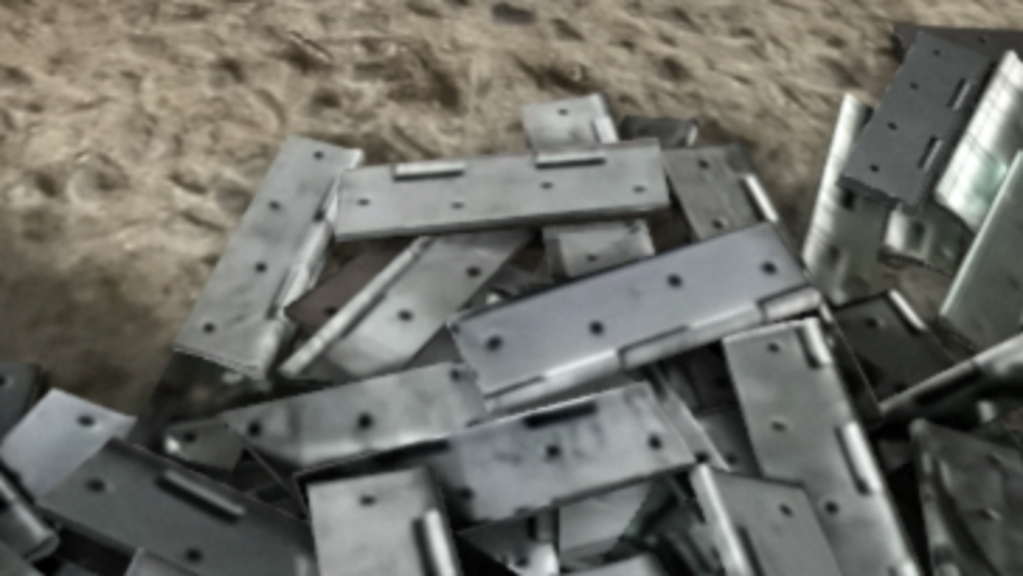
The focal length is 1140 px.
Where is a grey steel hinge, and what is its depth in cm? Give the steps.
Position in the image: (875, 167)
Opposite edges: (877, 105), (952, 141)
Apparent span = √((952 − 877)² + (141 − 105)²) = 83 px
Actual span ≈ 3.7 cm
Depth = focal length × actual span ÷ apparent span = 1140 × 3.7 ÷ 83 = 50.8 cm
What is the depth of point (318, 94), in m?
0.50
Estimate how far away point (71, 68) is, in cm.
48.9
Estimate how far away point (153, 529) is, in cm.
31.4
